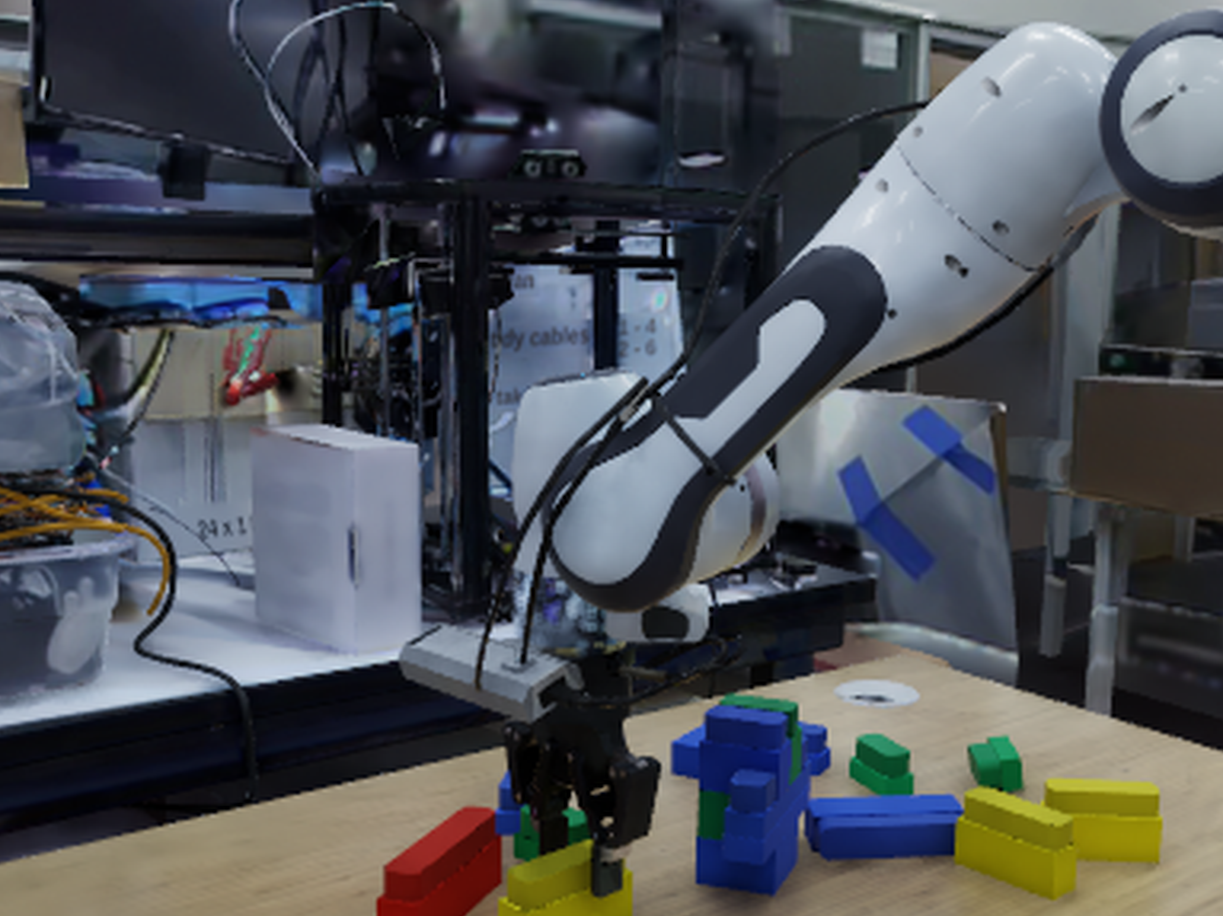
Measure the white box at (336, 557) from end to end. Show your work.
True size ≈ 23.0 cm
Endpoints: (333, 428), (339, 650)
Size in the image = √((339 − 333)² + (650 − 428)²) = 222 px
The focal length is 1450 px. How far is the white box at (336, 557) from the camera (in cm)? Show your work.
Distance from the camera = focal length × true size ÷ size in the image = 1450 × 23.0 ÷ 222 = 150.2 cm
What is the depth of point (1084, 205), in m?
0.793
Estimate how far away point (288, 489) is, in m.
1.504
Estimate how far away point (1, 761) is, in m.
1.191
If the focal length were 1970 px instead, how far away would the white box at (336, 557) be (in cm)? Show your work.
Distance from the camera = focal length × true size ÷ size in the image = 1970 × 23.0 ÷ 222 = 204.1 cm
